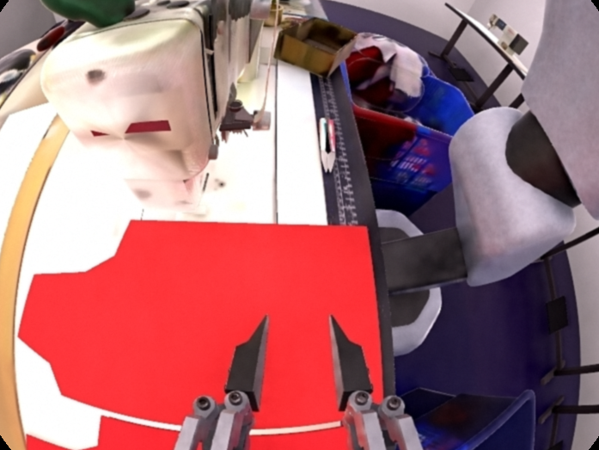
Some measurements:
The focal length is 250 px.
Operator: distance the sewing machine at (161, 61) and the thread snips at (324, 157)
A) 17.2 cm B) 27.9 cm C) 6.5 cm D) 10.6 cm
Robot: B)
Operator: What margin of depth does the brown box at (296, 43) have over point (129, 391)?
A) 11.0 cm B) 19.2 cm
Robot: B)
Operator: Taking depth into account, what's the distance between point (395, 177) and the brown box at (296, 43)?
A) 31.7 cm B) 16.2 cm C) 121.1 cm D) 61.9 cm
Robot: D)
